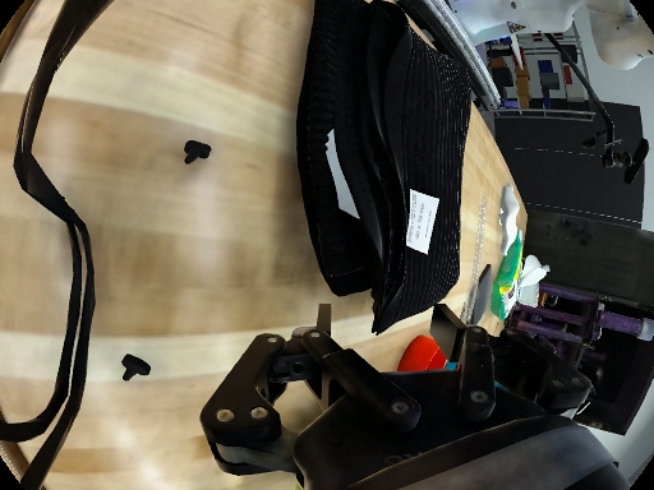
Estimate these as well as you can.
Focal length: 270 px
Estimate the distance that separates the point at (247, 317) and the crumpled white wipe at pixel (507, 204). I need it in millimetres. 572 mm
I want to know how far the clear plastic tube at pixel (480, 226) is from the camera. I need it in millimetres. 402 mm
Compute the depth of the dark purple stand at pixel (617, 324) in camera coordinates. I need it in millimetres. 572 mm
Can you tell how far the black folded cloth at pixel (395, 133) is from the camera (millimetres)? 157 mm
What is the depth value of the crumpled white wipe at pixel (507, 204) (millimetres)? 488 mm
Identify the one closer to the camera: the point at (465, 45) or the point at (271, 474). The point at (271, 474)
